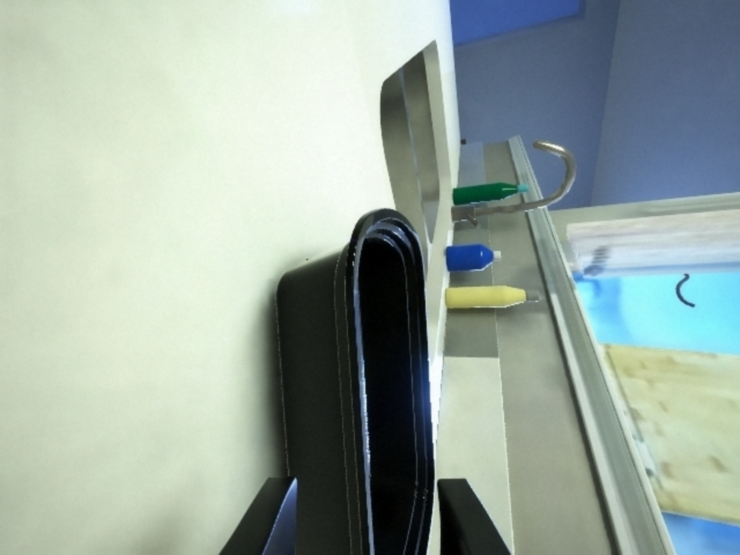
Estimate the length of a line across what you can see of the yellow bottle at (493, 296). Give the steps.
True size ≈ 19.6 cm
Opposite edges: (445, 296), (538, 296)
Size in pixels = 538 − 445 = 93 px
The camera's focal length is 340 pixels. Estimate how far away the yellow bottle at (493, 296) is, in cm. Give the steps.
Depth = focal length × true size ÷ size in pixels = 340 × 19.6 ÷ 93 = 71.7 cm
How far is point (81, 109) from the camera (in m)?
0.08
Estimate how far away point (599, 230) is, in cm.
86.3
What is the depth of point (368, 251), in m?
0.23
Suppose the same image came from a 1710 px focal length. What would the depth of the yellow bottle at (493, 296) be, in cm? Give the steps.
Depth = focal length × true size ÷ size in pixels = 1710 × 19.6 ÷ 93 = 360.4 cm
